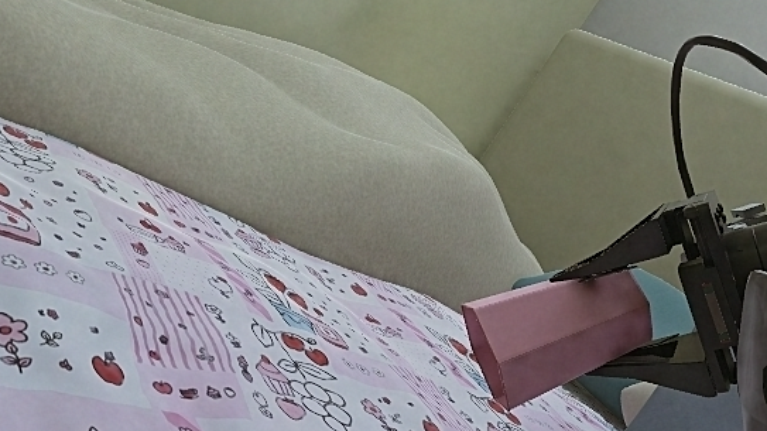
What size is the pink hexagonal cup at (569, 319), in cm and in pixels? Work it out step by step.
Actual size ≈ 11.2 cm
Opposite edges: (477, 361), (641, 288)
Size in pixels = sqrt((641 - 477)^2 + (361 - 288)^2) = 180 px
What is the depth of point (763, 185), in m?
1.67
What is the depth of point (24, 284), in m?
0.53
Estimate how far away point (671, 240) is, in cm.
46.0
